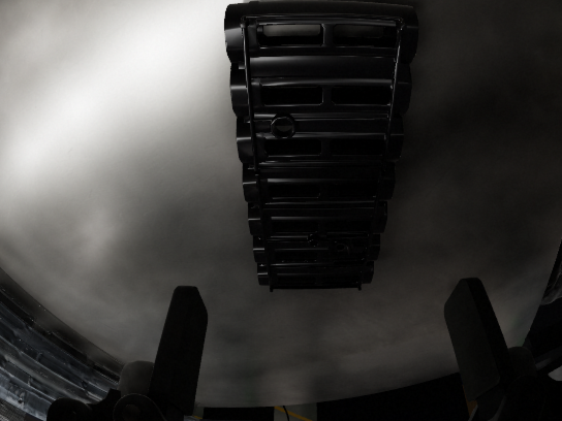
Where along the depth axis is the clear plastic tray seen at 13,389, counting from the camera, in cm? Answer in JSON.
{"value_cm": 22.2}

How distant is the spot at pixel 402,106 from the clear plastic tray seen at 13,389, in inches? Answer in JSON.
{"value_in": 16.7}

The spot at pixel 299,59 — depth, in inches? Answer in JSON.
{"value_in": 3.8}

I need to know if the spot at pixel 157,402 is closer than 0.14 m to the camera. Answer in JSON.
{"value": true}

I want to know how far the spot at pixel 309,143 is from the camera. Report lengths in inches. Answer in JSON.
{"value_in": 5.3}

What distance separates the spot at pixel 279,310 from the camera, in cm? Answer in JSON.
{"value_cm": 24.0}

